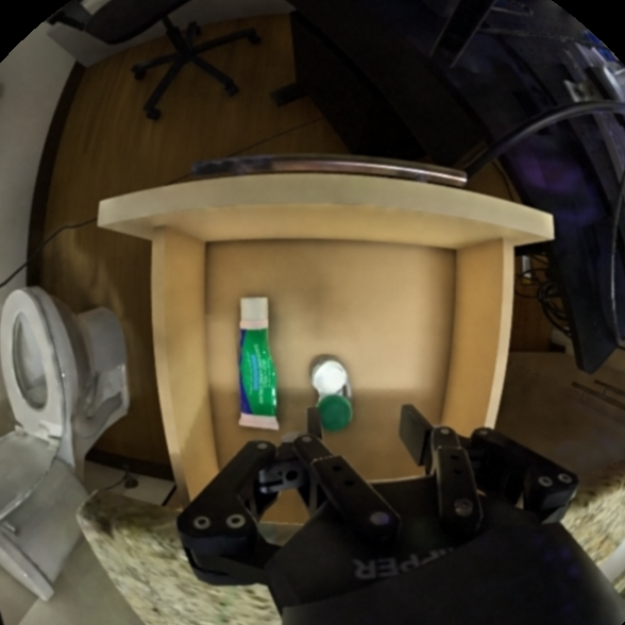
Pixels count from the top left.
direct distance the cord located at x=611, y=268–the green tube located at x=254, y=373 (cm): 38
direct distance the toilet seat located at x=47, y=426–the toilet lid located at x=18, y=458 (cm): 15
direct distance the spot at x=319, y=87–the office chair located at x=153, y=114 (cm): 69
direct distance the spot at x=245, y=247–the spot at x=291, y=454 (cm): 19
